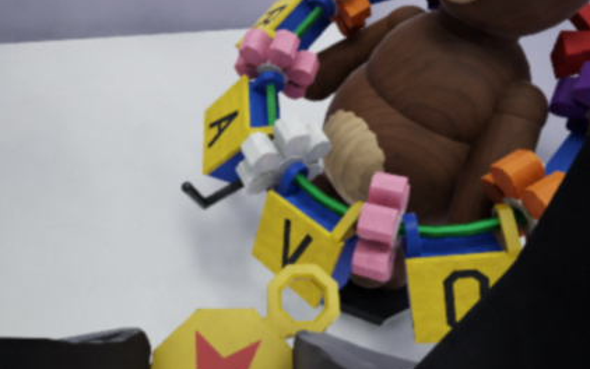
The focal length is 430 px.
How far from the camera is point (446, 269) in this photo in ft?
0.553

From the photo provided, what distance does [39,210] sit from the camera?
26.8cm

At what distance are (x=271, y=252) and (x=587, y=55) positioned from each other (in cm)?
16.0

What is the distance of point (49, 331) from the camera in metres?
0.219

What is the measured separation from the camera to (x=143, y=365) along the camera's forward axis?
10.3 cm

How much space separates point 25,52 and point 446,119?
0.374 metres

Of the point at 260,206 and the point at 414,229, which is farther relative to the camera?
the point at 260,206

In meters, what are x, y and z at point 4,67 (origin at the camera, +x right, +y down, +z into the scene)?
(-0.249, -0.100, 0.357)

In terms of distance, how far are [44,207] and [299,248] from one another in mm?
181

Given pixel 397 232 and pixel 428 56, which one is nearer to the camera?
pixel 397 232

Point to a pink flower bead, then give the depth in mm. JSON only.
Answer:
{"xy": [378, 243], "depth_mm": 171}

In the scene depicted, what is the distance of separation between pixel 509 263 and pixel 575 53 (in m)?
0.091

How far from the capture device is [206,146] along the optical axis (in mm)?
238

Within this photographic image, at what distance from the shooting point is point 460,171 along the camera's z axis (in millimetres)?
208

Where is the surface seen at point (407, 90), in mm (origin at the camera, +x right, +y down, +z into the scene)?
(53, -44, 202)

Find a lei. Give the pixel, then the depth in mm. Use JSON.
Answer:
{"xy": [252, 120], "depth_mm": 220}

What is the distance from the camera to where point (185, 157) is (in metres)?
0.338

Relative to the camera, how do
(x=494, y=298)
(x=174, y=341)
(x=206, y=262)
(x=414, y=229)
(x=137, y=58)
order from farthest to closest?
1. (x=137, y=58)
2. (x=206, y=262)
3. (x=414, y=229)
4. (x=174, y=341)
5. (x=494, y=298)

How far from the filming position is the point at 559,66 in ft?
0.614
